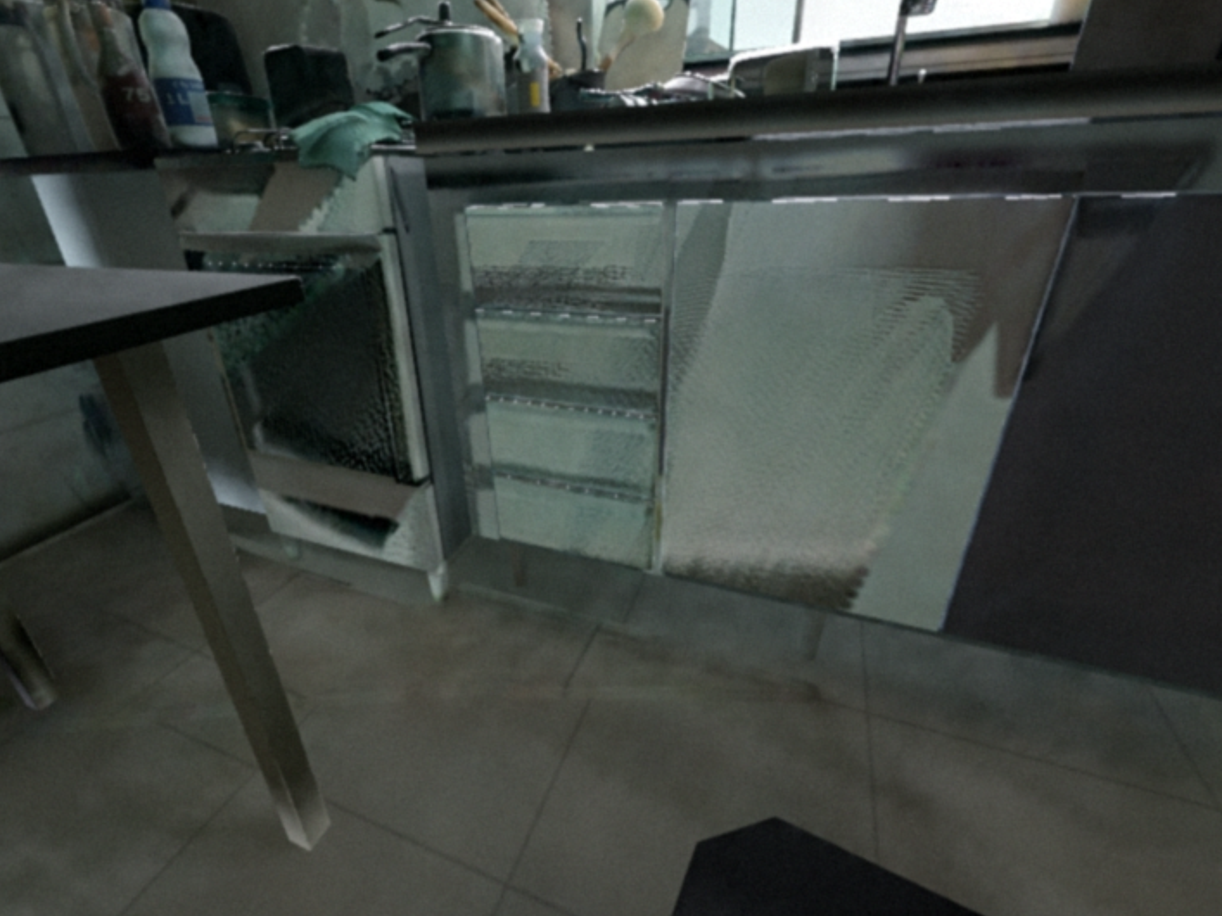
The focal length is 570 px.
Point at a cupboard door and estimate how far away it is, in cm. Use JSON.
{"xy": [802, 348], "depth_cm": 76.6}
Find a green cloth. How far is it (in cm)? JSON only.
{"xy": [317, 135], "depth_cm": 85.3}
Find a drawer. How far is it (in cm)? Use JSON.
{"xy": [534, 441], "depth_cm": 100.0}
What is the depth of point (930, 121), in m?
0.611
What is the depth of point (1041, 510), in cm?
73.6
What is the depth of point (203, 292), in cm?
51.0
